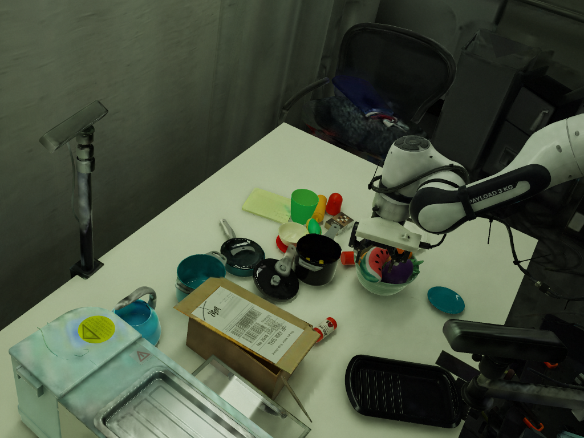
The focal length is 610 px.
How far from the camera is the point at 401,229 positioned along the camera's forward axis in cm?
128.0

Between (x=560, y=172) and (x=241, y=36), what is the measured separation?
1311 mm

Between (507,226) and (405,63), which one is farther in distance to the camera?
(405,63)

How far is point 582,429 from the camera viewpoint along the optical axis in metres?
1.379

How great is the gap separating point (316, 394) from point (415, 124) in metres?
1.439

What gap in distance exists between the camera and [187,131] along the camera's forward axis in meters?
2.060

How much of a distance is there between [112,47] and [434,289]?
1.035 m

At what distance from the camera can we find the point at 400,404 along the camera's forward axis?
1302mm

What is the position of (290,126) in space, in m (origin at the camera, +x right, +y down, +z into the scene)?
(-0.007, -0.317, 2.097)

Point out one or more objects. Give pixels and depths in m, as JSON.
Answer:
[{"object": "red toy", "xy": [334, 205], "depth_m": 1.739}, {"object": "plush watermelon slice", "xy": [373, 261], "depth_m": 1.446}, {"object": "black pot lid", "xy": [277, 271], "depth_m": 1.496}, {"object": "black ribbed tray", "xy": [426, 396], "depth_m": 1.332}, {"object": "brown cardboard box", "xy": [250, 324], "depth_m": 1.250}, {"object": "light blue toaster oven", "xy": [79, 366], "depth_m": 1.000}]

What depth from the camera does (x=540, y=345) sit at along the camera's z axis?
0.861 meters

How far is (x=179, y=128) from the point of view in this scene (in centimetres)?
200.7

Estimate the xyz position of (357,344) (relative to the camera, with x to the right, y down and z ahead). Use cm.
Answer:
(15.3, 29.1, 141.4)

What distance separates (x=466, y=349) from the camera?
33.68 inches

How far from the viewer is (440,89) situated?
8.179ft

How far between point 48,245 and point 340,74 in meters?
1.481

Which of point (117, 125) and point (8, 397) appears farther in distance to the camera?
point (117, 125)

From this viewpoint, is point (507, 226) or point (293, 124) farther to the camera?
point (293, 124)
